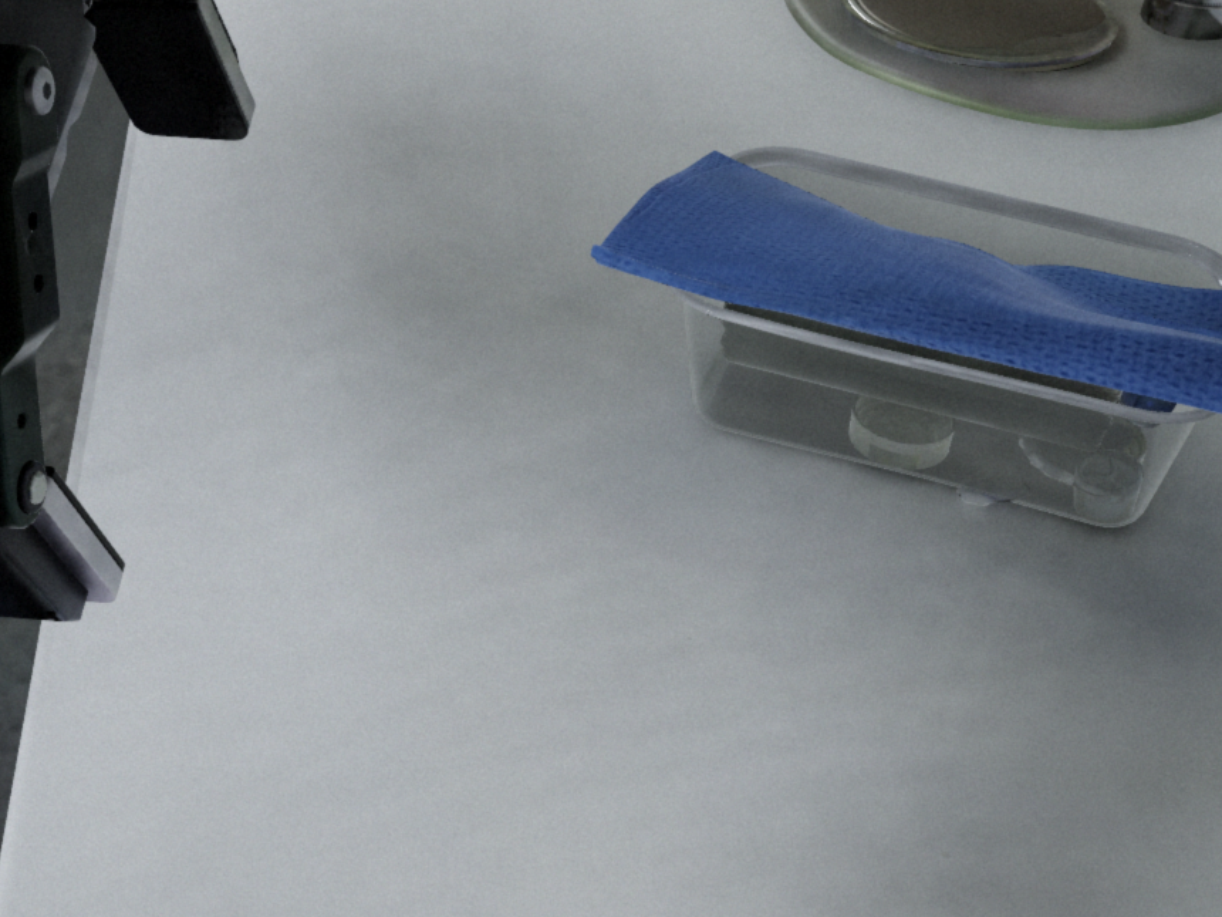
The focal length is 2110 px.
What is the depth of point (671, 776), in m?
0.530
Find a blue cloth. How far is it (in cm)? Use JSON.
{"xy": [1158, 346], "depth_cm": 53.7}
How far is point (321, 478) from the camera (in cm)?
62.1
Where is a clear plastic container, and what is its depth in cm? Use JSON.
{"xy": [802, 374], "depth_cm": 62.9}
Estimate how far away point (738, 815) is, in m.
0.521
